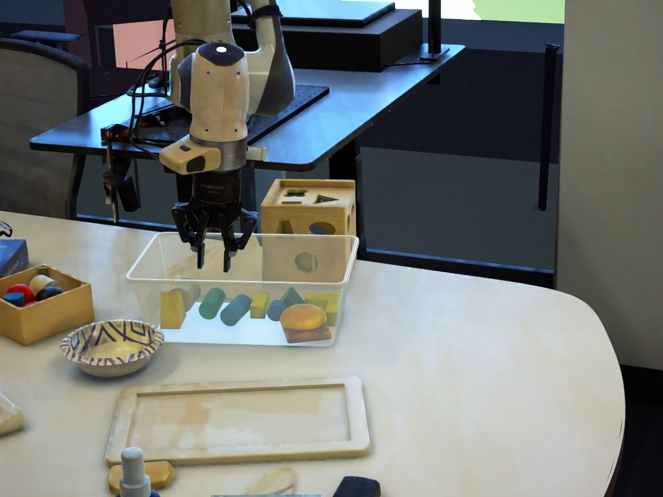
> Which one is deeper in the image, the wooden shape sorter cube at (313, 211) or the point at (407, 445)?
The wooden shape sorter cube at (313, 211).
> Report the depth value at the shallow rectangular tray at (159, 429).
5.5 feet.
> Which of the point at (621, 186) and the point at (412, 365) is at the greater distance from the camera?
The point at (621, 186).
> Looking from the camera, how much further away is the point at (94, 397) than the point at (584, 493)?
0.9 feet.
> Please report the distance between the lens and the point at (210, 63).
6.0 feet.
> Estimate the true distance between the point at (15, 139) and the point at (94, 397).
3.7 feet.
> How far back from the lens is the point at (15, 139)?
9.0 feet.
